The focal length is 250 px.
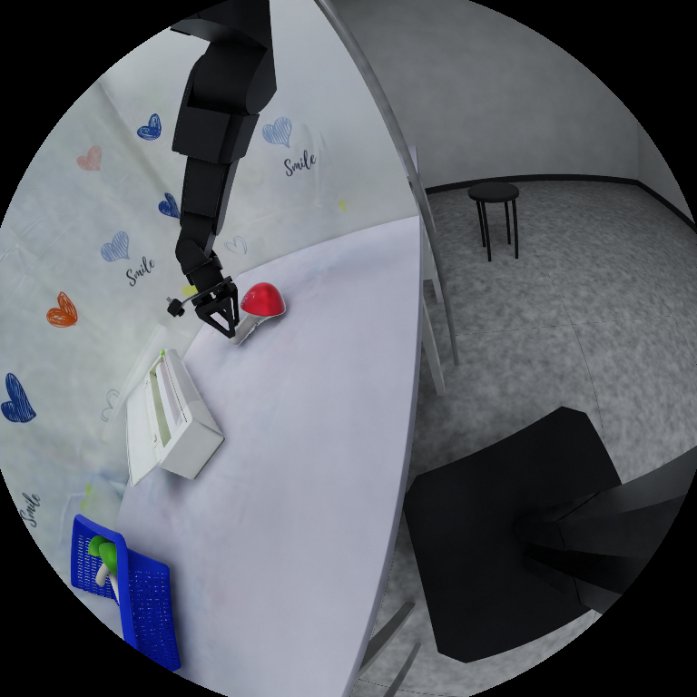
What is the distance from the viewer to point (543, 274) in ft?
3.759

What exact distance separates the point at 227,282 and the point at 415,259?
347 millimetres

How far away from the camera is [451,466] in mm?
609

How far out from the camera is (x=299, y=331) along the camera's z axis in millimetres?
426

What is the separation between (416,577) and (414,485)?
1.338ft

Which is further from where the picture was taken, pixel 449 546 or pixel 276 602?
pixel 449 546

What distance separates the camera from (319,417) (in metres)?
0.298

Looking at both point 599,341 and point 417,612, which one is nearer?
point 417,612

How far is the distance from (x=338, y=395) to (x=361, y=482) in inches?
4.44

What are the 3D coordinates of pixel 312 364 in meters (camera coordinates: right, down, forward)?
(-0.051, 0.023, 0.361)

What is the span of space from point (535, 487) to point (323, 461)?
60.0cm

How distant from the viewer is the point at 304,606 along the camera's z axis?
0.502 ft

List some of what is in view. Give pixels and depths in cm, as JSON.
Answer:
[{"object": "blue basket", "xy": [162, 566], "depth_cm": 19.7}, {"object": "red mushroom", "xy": [263, 300], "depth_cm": 43.6}, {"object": "white roll", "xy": [163, 395], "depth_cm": 38.4}, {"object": "wrap dispenser", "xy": [141, 440], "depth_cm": 30.8}]

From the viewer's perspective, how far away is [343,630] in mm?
127

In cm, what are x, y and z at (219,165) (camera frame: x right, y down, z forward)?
(-18.9, -26.7, 26.9)

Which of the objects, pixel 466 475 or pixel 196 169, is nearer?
pixel 196 169

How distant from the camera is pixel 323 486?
0.781 ft

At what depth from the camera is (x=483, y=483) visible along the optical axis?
54.0cm
